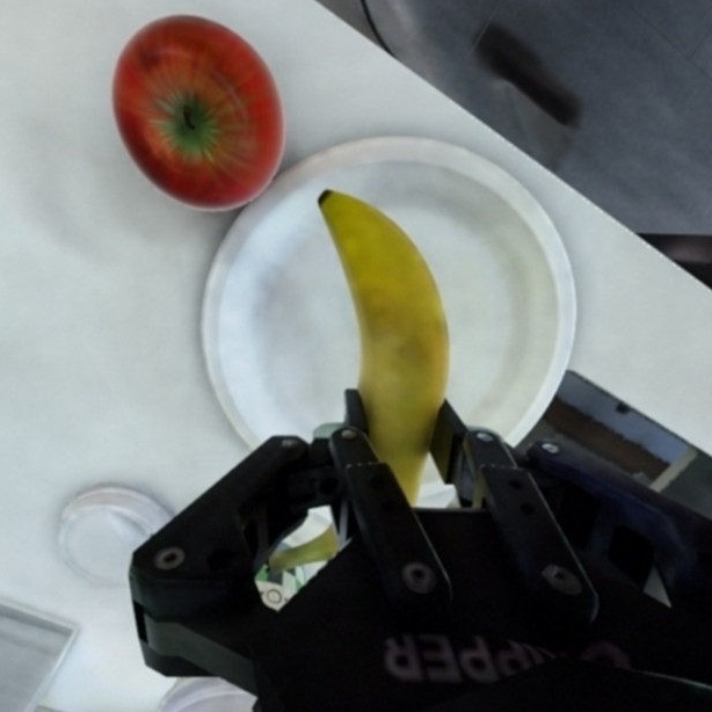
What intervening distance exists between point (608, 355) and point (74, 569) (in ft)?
1.343

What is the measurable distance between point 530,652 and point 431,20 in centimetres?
121.2

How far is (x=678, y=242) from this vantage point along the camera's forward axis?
67.6 cm

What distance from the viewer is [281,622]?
6.7 cm

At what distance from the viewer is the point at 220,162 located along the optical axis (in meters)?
0.158

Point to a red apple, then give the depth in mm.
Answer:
(205, 104), 148 mm

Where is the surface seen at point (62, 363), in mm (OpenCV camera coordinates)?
(-194, 5, 246)

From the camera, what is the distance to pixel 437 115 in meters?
0.224

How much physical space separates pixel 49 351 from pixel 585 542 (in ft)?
0.983

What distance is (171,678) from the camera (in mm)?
340

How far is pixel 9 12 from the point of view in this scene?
0.626ft

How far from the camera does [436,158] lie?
8.23 inches

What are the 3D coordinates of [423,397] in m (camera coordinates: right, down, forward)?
(0.024, 0.015, 0.146)

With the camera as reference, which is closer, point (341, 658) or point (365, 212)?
point (341, 658)

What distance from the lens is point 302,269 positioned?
0.237m

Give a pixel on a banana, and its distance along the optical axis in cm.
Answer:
(393, 307), 13.8 cm

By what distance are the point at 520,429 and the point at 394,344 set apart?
0.163m

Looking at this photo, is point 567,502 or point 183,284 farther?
point 183,284

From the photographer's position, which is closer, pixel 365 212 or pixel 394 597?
pixel 394 597
